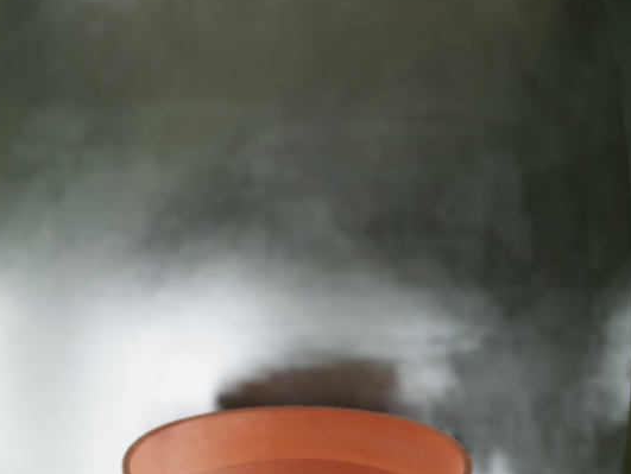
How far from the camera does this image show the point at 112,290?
0.148 meters

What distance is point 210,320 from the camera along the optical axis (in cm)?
14.7

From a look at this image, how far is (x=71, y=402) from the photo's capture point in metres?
0.143

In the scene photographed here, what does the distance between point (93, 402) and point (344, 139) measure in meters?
0.115

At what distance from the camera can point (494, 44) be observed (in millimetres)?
158

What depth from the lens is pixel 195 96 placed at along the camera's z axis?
0.515ft

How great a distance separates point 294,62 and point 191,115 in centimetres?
3.8

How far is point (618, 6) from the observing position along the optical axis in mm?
148

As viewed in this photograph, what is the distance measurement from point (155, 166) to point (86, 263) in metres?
0.038

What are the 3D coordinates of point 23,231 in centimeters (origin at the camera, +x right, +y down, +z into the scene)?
(-9.9, 0.0, 15.1)

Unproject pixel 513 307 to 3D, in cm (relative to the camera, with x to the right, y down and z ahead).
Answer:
(6.0, 2.2, 14.6)

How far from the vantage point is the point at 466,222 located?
0.490 feet

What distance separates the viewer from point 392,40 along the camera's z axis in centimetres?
15.9

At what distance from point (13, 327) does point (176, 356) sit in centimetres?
5.9

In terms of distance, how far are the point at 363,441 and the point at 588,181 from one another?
0.357 ft

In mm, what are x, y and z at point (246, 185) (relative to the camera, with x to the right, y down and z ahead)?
(-21, -15, 152)

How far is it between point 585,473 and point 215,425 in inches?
4.61

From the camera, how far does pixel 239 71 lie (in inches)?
6.21
